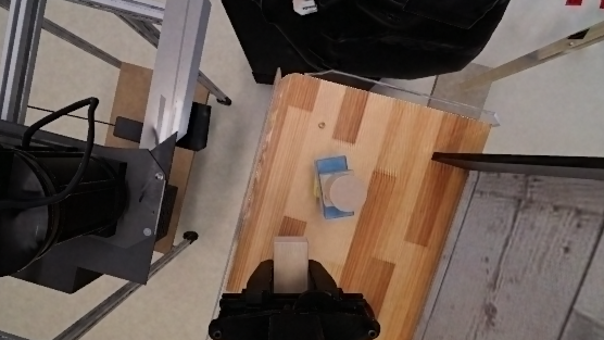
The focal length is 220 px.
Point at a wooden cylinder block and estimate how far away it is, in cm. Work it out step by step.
Pixel: (351, 197)
Opposite edges: (330, 176), (361, 206)
Apparent size = √((361 − 330)² + (206 − 176)²) = 43 px
True size ≈ 3.6 cm
Distance from the camera = focal length × true size / apparent size = 220 × 3.6 / 43 = 18.4 cm
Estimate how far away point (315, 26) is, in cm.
38.1
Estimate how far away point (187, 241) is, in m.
0.76
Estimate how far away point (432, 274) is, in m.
0.28
